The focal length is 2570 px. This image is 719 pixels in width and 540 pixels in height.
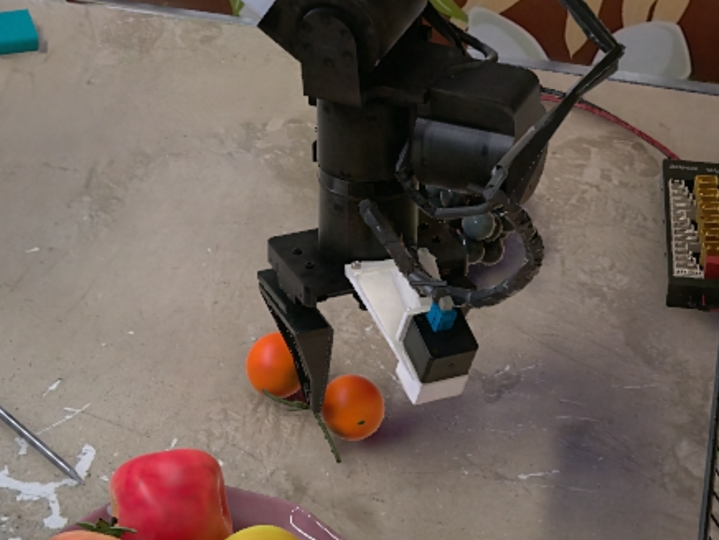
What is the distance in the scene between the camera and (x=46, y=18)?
1870 mm

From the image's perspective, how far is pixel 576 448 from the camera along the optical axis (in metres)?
1.544

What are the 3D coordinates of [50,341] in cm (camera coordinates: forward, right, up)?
(159.6, -19.2, -4.4)

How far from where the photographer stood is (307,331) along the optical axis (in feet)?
4.767

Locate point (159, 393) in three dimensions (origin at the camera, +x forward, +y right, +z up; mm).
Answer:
(1563, -122, -75)

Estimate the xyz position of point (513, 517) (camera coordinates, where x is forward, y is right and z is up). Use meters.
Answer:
(1.496, 0.090, -0.144)

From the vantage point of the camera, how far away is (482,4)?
189.6 centimetres

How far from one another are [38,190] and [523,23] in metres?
0.405

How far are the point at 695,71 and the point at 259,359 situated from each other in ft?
1.691

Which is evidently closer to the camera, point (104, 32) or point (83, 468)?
point (83, 468)

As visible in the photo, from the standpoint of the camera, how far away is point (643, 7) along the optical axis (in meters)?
1.875

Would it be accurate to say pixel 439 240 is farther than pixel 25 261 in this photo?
No

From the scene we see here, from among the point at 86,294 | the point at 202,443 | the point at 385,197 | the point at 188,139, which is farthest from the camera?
the point at 188,139

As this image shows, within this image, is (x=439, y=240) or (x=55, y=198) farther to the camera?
(x=55, y=198)

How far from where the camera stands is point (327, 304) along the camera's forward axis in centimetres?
163.7

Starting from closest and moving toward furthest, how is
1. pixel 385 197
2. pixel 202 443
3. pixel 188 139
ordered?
pixel 385 197 < pixel 202 443 < pixel 188 139

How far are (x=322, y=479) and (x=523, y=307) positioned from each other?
208 mm

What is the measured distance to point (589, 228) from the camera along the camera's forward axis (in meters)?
1.711

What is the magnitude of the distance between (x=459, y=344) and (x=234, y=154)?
1.314 feet

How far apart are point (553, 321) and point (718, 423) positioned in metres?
0.550

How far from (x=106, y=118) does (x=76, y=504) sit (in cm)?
38.0

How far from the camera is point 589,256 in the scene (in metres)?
1.688

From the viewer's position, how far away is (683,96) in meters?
1.836
